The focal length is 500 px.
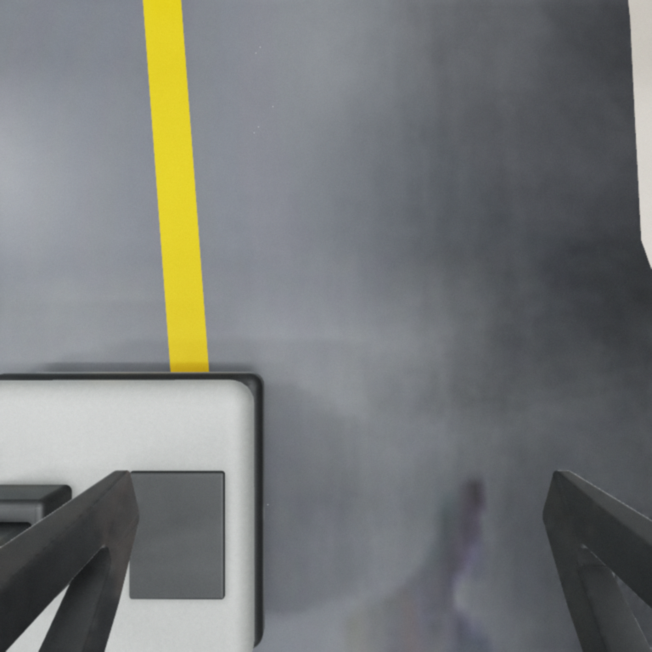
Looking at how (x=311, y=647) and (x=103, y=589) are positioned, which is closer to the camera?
(x=103, y=589)

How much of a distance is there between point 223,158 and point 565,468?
0.90m

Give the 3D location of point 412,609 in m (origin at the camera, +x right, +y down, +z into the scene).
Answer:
(0.167, 0.549, 0.976)

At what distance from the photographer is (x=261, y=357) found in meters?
0.98

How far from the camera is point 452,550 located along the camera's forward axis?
976 mm

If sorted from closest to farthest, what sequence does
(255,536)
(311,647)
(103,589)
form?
(103,589), (255,536), (311,647)

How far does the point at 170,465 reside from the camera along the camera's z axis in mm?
793

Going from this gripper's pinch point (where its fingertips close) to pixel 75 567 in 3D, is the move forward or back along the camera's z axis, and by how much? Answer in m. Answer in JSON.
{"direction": "back", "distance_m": 0.026}

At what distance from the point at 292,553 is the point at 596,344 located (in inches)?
28.24

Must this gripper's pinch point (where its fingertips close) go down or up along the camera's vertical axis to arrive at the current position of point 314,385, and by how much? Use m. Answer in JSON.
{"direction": "down", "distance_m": 0.079}

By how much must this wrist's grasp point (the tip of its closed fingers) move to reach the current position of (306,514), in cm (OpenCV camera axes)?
(-4.2, 33.1, 87.1)

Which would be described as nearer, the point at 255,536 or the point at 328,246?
the point at 255,536

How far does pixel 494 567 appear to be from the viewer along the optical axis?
975 millimetres

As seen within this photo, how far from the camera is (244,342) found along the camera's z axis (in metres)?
0.98

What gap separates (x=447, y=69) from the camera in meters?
0.99

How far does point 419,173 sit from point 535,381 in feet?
1.52

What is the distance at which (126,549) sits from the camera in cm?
10.4

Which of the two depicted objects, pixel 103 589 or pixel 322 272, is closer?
pixel 103 589

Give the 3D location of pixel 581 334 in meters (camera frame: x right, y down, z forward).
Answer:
(0.496, 0.016, 0.977)

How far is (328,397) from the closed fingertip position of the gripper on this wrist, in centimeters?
87.9

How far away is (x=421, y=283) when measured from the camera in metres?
0.98

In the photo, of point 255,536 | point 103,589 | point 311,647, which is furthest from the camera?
point 311,647

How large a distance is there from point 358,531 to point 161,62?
1.00m

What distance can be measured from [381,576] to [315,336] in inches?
19.06

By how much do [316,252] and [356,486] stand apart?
0.46 m

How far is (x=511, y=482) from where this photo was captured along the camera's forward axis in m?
0.98

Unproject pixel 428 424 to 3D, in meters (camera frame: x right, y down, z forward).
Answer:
(0.199, 0.191, 0.979)
